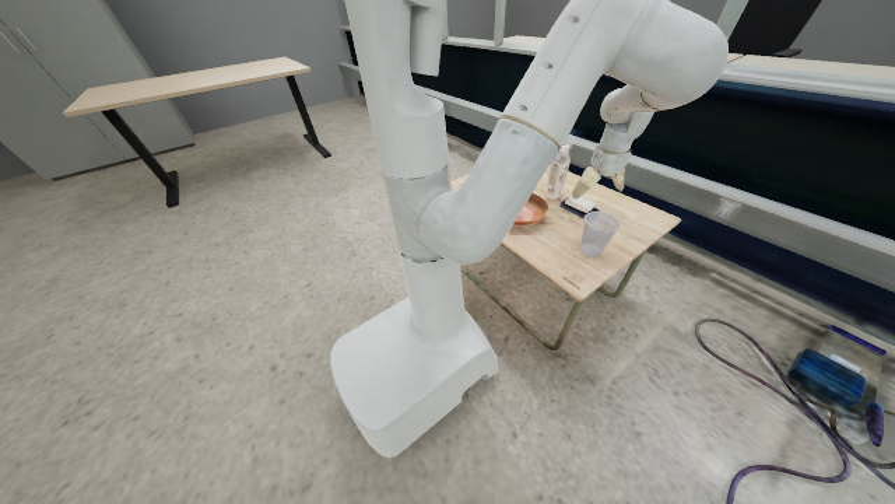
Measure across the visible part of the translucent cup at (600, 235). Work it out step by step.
True size ~ 14.2 cm
Edge pixels: (597, 256), (604, 212)
Apparent size = sqrt((604 - 597)**2 + (256 - 212)**2) = 45 px
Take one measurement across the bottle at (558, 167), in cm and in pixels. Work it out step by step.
True size ~ 19.1 cm
Edge pixels: (551, 198), (563, 151)
Apparent size = sqrt((563 - 551)**2 + (198 - 151)**2) = 49 px
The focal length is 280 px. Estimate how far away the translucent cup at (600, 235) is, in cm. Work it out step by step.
Depth = focal length * true size / apparent size = 280 * 14.2 / 45 = 88.4 cm
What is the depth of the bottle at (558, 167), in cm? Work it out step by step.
Depth = focal length * true size / apparent size = 280 * 19.1 / 49 = 109.1 cm
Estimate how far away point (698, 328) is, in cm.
119.6
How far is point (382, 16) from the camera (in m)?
0.37
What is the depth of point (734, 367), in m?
1.07
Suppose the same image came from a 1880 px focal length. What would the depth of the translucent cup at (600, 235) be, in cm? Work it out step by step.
Depth = focal length * true size / apparent size = 1880 * 14.2 / 45 = 593.2 cm
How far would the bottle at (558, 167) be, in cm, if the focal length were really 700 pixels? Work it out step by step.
Depth = focal length * true size / apparent size = 700 * 19.1 / 49 = 272.9 cm
